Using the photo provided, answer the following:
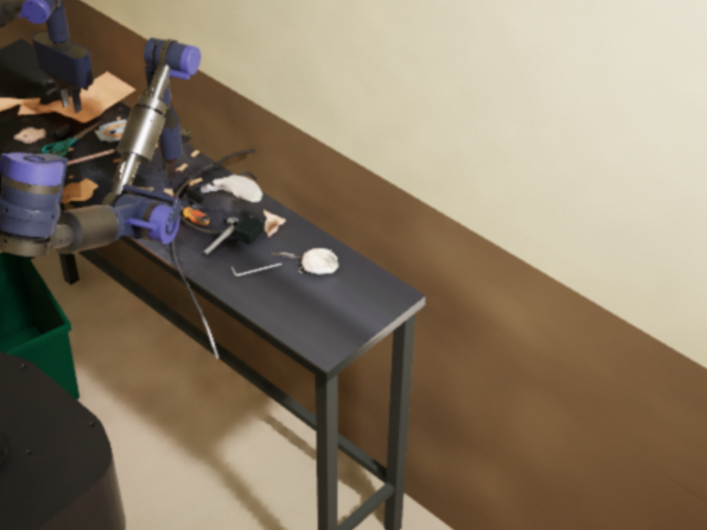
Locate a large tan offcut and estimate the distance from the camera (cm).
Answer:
(35,109), 309.8 cm

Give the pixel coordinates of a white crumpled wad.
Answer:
[244,186]

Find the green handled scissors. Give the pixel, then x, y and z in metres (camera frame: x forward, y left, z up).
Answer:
[73,140], at (3.005, 0.693, 0.308)

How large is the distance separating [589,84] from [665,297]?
433 millimetres

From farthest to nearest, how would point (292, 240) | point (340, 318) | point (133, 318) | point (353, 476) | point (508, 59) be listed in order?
point (133, 318), point (353, 476), point (292, 240), point (340, 318), point (508, 59)

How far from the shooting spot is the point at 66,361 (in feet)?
11.28

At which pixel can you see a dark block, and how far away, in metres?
(254, 228), 2.739 metres

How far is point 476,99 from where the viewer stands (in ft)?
7.67

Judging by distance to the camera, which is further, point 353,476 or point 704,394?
point 353,476

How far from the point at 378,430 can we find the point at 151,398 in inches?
28.91

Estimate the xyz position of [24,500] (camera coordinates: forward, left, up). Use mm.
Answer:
(2817, 763, -544)

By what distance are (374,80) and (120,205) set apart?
22.93 inches

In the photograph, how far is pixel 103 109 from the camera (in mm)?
3101

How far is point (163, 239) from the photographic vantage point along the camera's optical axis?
2.39 metres

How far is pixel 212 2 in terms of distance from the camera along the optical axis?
2782 millimetres

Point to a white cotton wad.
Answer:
[325,261]

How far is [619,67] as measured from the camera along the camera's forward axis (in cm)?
205.3

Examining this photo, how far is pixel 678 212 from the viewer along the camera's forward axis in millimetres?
2127

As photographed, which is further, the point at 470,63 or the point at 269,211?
the point at 269,211

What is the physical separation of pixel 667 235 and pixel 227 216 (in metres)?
1.07

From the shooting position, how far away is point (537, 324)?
2.56 metres

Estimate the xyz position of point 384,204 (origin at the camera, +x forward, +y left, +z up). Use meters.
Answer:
(2.719, -0.069, 0.136)
